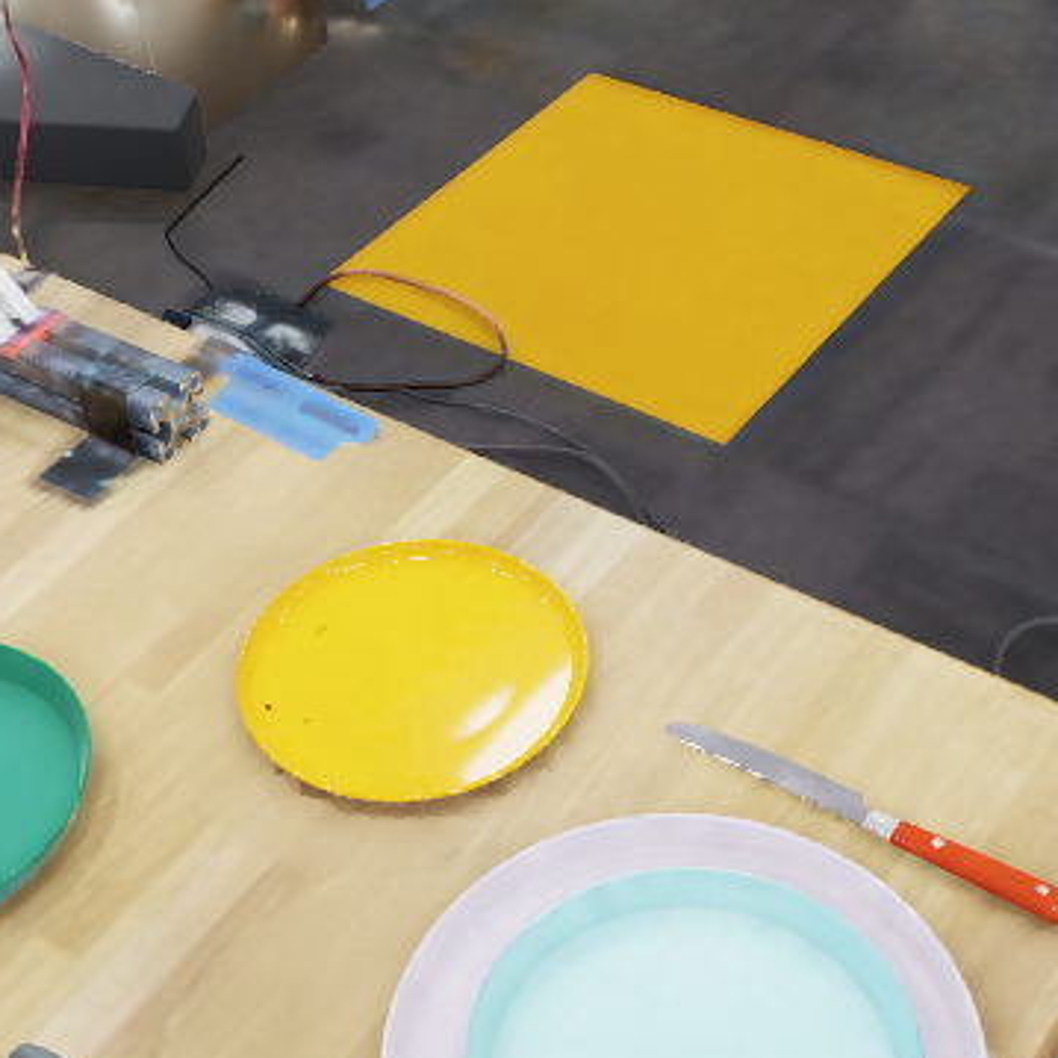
the yellow plate at (369,691) width (real) (inches)	7
measured distance the table knife at (1024,888) to the yellow plate at (369,691) (inches)	13
